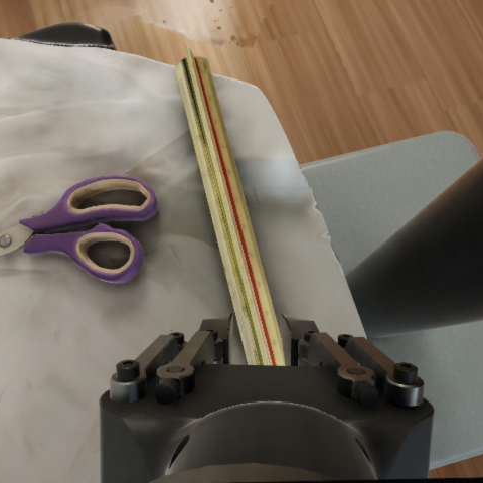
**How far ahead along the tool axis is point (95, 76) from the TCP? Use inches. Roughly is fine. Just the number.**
5

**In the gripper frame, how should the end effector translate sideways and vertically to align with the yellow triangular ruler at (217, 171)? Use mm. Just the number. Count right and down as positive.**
[-24, -80]

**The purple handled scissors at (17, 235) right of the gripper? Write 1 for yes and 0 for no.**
0

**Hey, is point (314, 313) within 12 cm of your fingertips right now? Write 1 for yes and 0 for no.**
1

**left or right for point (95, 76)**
left

